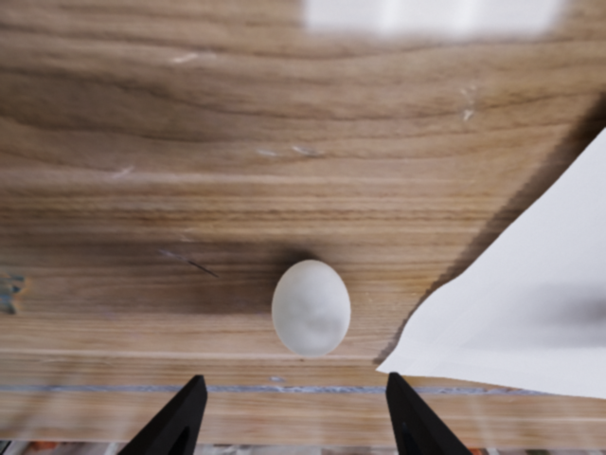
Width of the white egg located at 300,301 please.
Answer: Looks like 4.1 centimeters.
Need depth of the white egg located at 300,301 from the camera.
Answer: Somewhere near 10.7 centimeters.
